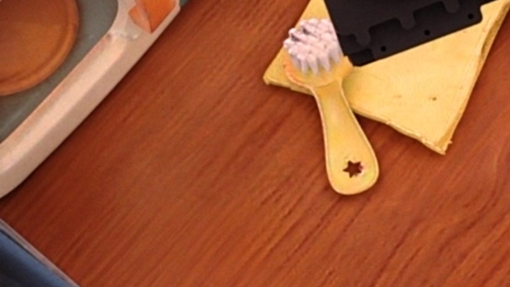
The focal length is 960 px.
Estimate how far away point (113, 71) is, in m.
0.543
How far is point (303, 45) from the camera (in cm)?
52.0
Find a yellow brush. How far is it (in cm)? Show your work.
Location: (308, 50)
Edge pixels: (300, 24), (367, 188)
Size in the image = sqrt((367 - 300)^2 + (188 - 24)^2) = 177 px
True size ≈ 9.7 cm
Depth = focal length * true size / size in the image = 960 * 9.7 / 177 = 52.6 cm
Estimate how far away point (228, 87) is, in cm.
55.2
